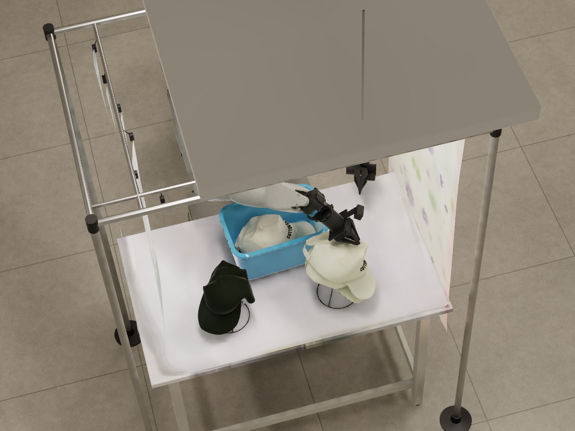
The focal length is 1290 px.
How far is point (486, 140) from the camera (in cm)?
563.8
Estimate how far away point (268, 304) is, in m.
4.313
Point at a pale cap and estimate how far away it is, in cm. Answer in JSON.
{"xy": [342, 268], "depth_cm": 409.6}
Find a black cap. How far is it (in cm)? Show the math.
Pixel: (232, 280)
Edges: (204, 330), (245, 268)
Span in pixels = sqrt((245 - 204)^2 + (330 - 268)^2) = 74 px
True span: about 24.5 cm
Depth = focal length * true span / span in pixels = 1290 * 24.5 / 74 = 427.1 cm
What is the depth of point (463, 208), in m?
5.427
